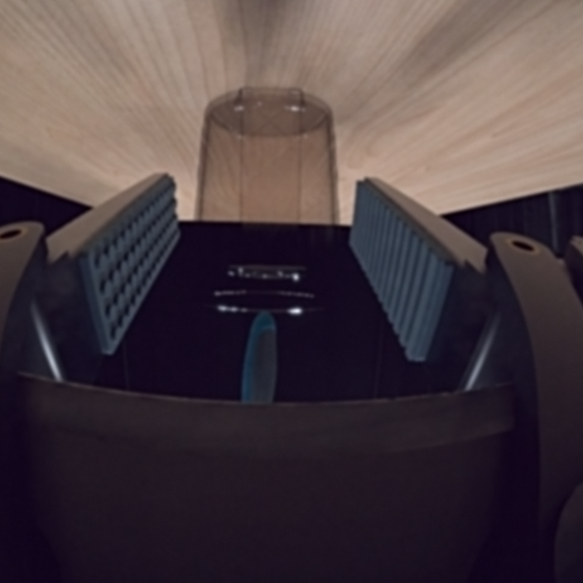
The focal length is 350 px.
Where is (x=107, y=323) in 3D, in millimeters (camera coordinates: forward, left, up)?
(59, 34, -7)

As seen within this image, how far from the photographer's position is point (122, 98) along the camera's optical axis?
14.0 cm

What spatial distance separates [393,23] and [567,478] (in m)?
0.123

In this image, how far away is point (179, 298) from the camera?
1820 mm

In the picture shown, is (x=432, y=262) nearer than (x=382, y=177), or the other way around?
(x=432, y=262)

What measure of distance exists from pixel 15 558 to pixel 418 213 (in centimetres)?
8.3

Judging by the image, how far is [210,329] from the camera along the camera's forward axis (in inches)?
70.83

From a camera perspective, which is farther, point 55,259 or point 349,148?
point 349,148

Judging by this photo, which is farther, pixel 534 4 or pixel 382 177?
pixel 382 177

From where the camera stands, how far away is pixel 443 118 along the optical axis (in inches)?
6.52

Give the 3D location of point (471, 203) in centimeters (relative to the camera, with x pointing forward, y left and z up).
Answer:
(43.2, -25.2, 11.3)

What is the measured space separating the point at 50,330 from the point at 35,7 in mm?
104

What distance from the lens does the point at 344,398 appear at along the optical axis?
1914 mm

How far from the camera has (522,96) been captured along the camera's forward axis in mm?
124

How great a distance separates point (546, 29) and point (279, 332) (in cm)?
174.7

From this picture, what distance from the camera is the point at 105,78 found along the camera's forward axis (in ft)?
0.383

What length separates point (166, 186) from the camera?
3.70 inches

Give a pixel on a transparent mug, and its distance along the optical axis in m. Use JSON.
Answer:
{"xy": [259, 187], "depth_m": 0.112}
